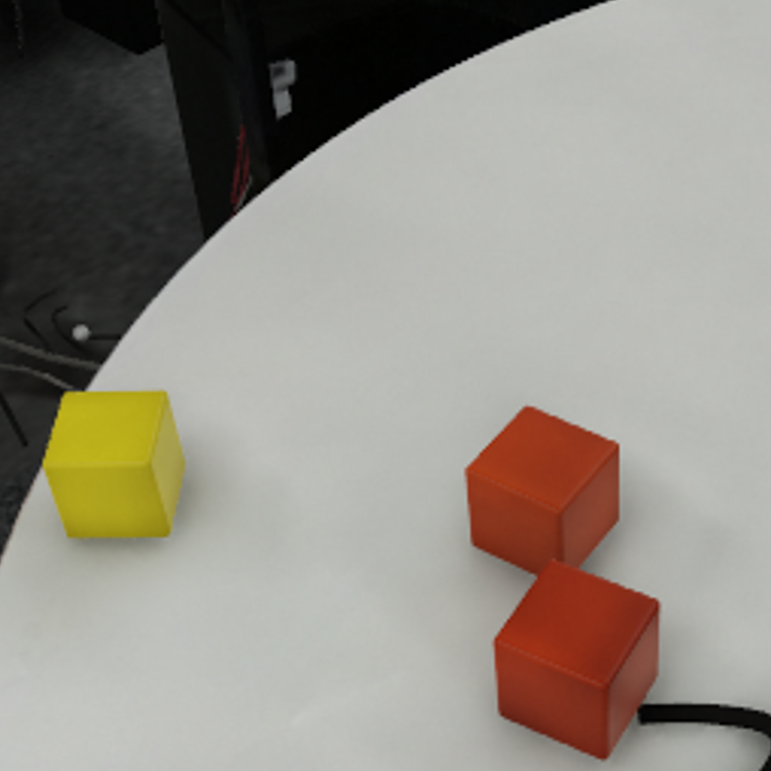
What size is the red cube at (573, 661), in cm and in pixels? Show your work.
True span ≈ 6.8 cm
Opposite edges: (542, 733), (609, 580)
Apparent span = √((609 − 542)² + (733 − 580)²) = 167 px
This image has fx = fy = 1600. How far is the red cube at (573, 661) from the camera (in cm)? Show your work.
Distance from the camera = focal length × true span / apparent span = 1600 × 6.8 / 167 = 65.1 cm
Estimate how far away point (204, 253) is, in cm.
89.6
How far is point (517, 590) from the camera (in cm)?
70.6
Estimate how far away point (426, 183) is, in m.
0.926
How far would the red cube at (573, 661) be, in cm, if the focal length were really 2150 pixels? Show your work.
Distance from the camera = focal length × true span / apparent span = 2150 × 6.8 / 167 = 87.5 cm
